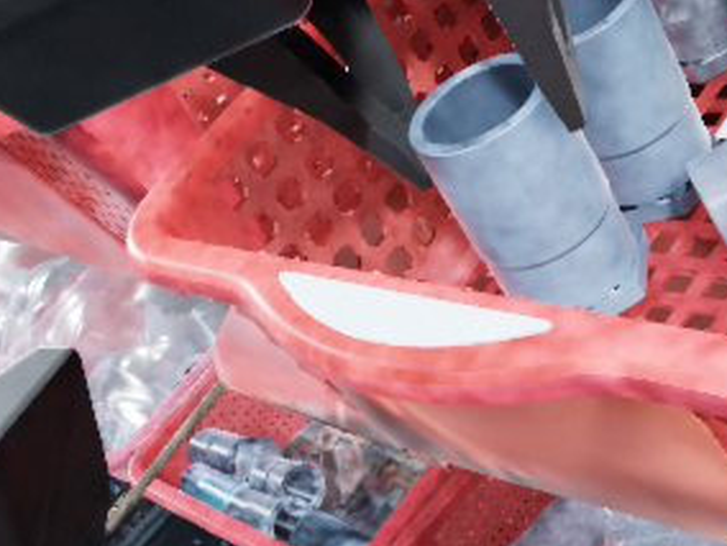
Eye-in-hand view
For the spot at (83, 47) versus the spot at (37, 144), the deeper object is the spot at (37, 144).
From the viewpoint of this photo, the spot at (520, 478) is 0.254 meters away.
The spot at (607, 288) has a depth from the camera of 0.269 meters.
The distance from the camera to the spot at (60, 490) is 0.079 meters.
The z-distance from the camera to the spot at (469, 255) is 0.337 meters.
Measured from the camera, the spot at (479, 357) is 0.183 meters away.
